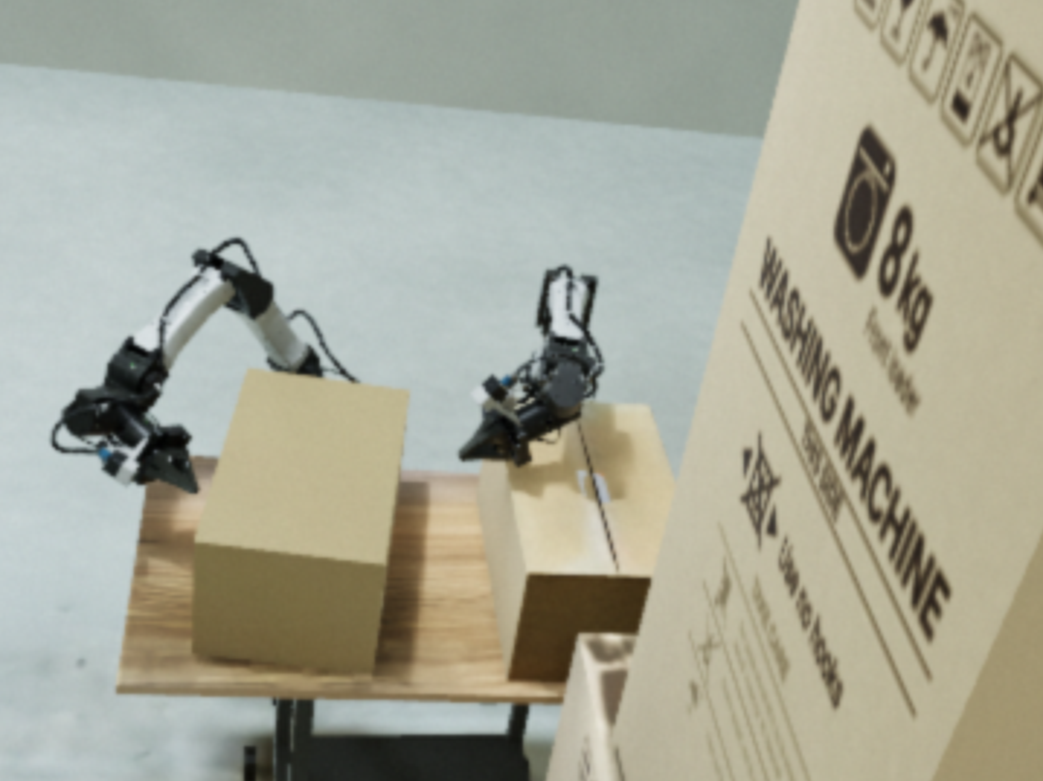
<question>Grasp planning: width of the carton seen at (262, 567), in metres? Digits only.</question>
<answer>0.28</answer>
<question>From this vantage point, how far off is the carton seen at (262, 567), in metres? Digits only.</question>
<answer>2.20</answer>
